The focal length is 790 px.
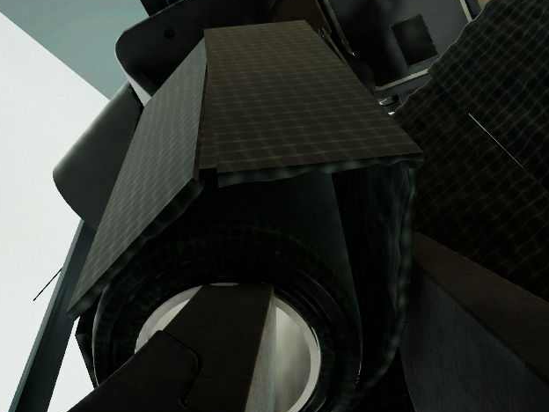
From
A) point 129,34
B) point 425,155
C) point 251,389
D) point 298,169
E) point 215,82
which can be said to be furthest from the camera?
point 129,34

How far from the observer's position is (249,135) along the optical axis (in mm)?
100

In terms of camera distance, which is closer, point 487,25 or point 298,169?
point 298,169

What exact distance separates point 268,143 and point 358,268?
3.2 centimetres

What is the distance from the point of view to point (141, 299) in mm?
92

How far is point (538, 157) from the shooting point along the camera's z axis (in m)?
0.13

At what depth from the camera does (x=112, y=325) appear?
0.306 ft

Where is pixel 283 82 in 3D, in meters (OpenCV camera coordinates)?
(0.001, -0.019, 0.126)

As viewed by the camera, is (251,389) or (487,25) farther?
(487,25)

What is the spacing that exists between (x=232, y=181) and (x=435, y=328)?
29 millimetres

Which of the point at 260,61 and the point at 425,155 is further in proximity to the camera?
the point at 425,155

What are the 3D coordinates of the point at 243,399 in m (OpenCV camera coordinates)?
(-0.003, 0.016, 0.065)

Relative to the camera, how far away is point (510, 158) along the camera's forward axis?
139 mm

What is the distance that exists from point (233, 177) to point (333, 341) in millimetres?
23

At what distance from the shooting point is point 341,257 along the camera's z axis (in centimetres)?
10.1

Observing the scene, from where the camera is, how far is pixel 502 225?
0.418 ft

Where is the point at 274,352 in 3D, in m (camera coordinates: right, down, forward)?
(0.000, 0.018, 0.096)

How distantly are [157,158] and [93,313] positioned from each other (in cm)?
2.6

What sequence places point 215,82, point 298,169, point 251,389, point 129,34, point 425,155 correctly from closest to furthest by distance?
1. point 251,389
2. point 298,169
3. point 215,82
4. point 425,155
5. point 129,34

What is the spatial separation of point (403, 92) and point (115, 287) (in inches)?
8.12

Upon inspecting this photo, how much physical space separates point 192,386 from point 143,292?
0.03m

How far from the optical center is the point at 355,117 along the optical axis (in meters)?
0.10

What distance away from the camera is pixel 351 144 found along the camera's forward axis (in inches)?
3.67
